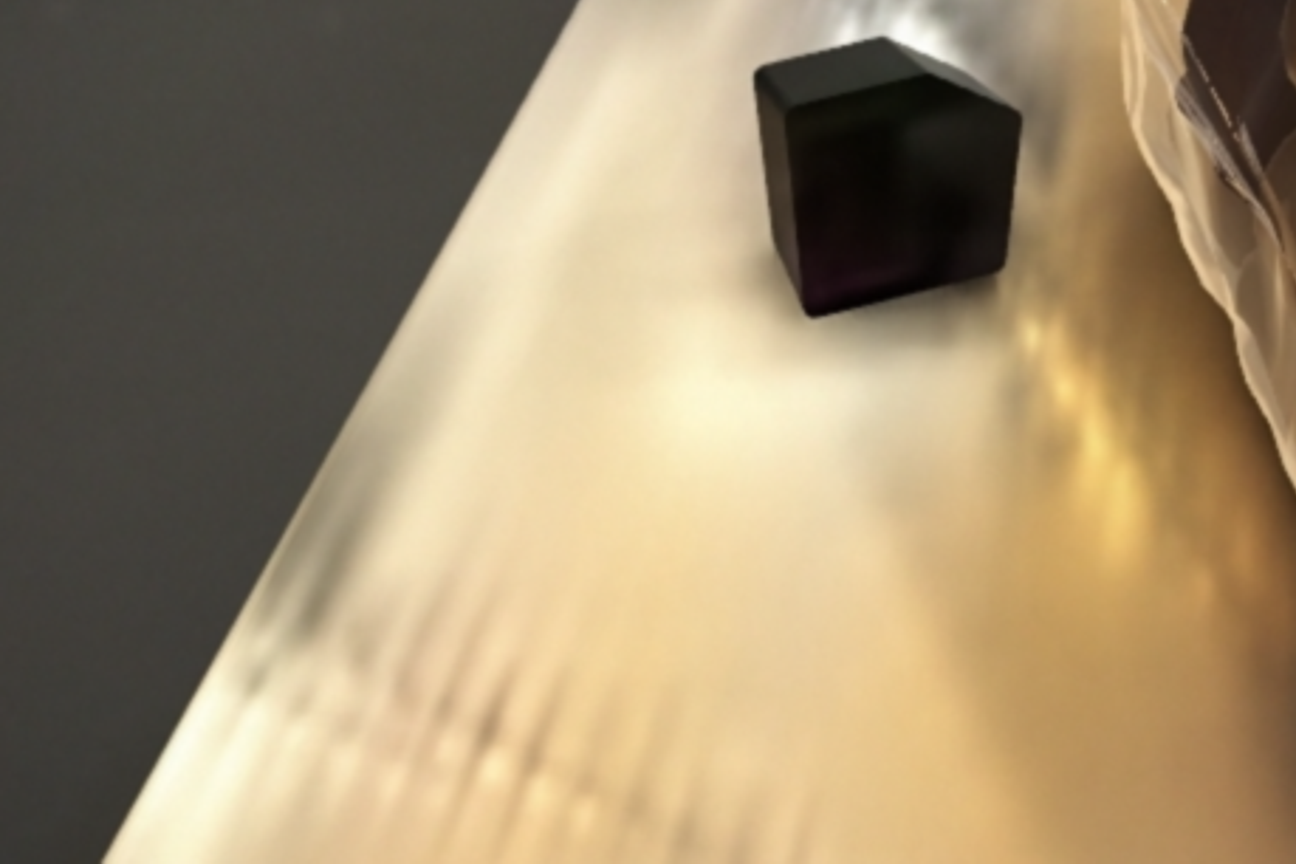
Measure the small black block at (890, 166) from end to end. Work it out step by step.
Actual size ≈ 3.9 cm
Endpoints: (768, 196), (1021, 135)
Size in the image = sqrt((1021 - 768)^2 + (196 - 135)^2) = 260 px
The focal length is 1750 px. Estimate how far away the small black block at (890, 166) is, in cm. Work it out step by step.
Depth = focal length * actual size / size in the image = 1750 * 3.9 / 260 = 26.2 cm
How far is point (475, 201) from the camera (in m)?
0.300
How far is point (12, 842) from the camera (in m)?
1.407
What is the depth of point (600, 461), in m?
0.248
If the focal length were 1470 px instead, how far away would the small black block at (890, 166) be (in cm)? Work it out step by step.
Depth = focal length * actual size / size in the image = 1470 * 3.9 / 260 = 22.1 cm
